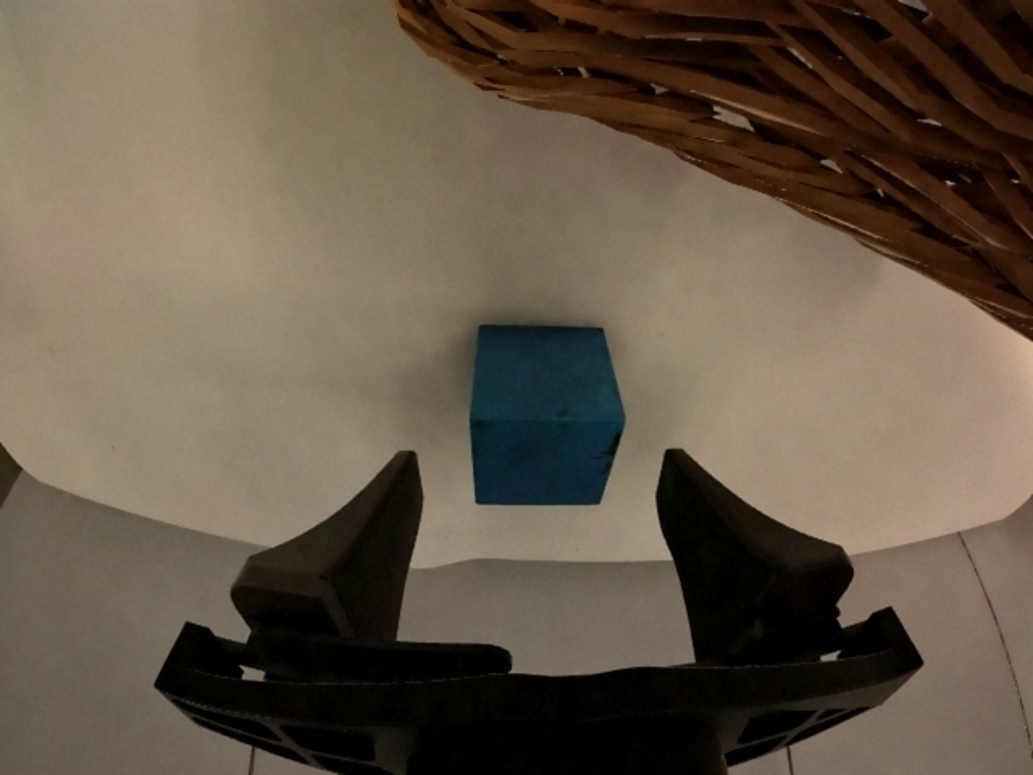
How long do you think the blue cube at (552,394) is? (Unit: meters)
0.068 m

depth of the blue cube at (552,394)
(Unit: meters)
0.145 m

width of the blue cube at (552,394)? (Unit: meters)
0.048 m

